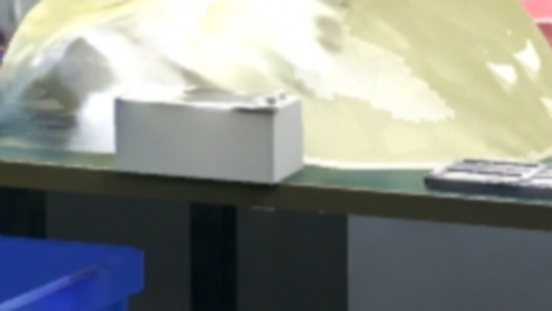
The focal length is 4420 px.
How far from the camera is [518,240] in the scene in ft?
18.25

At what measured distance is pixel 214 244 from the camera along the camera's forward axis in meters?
4.79

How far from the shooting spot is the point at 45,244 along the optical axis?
12.845ft

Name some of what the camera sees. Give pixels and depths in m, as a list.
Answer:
- grey box [270, 133]: 3.706 m

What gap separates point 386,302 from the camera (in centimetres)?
564.9

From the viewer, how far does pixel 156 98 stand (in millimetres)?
3752

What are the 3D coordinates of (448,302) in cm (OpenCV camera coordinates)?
(22.0, 18.7, 561.5)

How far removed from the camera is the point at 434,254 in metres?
5.61

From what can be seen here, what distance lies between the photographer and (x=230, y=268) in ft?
15.78

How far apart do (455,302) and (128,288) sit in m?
1.80

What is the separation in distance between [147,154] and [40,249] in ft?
0.68

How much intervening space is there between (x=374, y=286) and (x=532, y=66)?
183.1cm

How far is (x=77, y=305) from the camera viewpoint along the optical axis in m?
3.77

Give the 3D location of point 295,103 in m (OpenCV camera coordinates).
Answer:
(0.017, -0.044, 3.744)
